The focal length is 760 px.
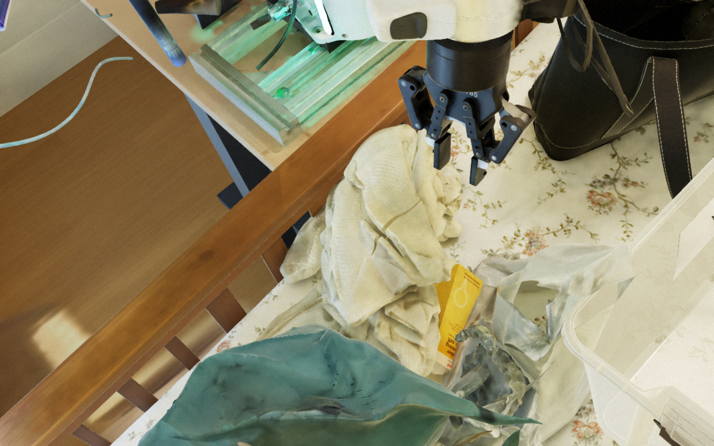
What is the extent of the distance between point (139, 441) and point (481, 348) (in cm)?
36.2

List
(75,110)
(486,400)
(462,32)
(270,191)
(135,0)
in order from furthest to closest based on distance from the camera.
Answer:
1. (135,0)
2. (270,191)
3. (75,110)
4. (486,400)
5. (462,32)

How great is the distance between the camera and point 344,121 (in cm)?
106.1

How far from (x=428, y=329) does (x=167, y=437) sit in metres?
0.345

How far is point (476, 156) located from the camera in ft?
2.429

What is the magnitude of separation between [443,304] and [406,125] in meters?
0.259

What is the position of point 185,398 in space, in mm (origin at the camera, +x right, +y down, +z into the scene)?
(-155, 158, 689)

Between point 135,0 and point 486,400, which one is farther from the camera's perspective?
point 135,0

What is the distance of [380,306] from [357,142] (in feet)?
0.874

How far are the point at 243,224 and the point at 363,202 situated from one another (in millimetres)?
170

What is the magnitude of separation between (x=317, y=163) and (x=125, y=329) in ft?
1.069

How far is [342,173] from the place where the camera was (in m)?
1.087

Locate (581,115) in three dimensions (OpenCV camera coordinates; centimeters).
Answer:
(28.8, -13.8, 98.0)

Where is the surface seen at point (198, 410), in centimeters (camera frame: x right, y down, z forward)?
(-14.0, 16.6, 67.7)

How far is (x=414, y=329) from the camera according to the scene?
34.32 inches

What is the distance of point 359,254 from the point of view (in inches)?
35.66

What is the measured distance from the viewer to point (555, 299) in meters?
0.669

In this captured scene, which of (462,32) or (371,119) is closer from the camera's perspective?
(462,32)

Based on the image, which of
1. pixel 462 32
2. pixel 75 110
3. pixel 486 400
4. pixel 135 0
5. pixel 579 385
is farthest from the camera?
pixel 135 0

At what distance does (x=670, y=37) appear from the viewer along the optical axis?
45.69 inches

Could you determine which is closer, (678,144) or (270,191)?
(678,144)

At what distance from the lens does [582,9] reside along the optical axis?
0.679 meters

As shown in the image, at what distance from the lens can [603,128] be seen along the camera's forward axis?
101.4cm
